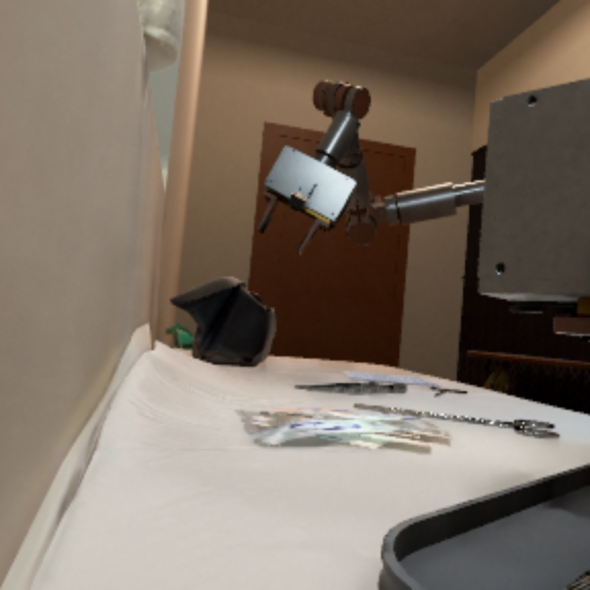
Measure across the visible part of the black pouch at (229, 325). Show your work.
Actual size: about 13.3 cm
Opposite edges: (211, 280), (246, 366)
Size in the image = sqrt((246 - 211)^2 + (366 - 280)^2) = 93 px
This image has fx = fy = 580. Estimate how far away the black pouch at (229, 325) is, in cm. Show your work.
Depth = focal length * actual size / size in the image = 580 * 13.3 / 93 = 82.9 cm
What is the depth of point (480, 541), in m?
0.178
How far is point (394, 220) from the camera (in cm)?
129.4
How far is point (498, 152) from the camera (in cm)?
24.1
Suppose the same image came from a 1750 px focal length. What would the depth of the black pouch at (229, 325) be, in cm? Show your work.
Depth = focal length * actual size / size in the image = 1750 * 13.3 / 93 = 250.3 cm
